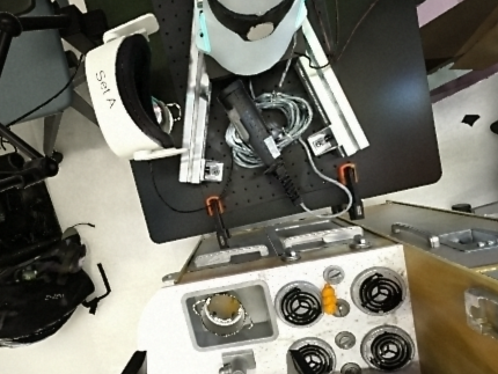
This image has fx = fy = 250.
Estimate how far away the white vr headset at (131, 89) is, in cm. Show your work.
Actual size ≈ 20.5 cm
Opposite edges: (116, 27), (149, 159)
Size in pixels = √((149 − 116)² + (159 − 27)²) = 136 px
Depth = focal length × actual size / size in pixels = 250 × 20.5 / 136 = 37.7 cm
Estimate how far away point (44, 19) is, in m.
0.427
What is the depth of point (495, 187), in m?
1.108
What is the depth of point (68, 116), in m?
1.256
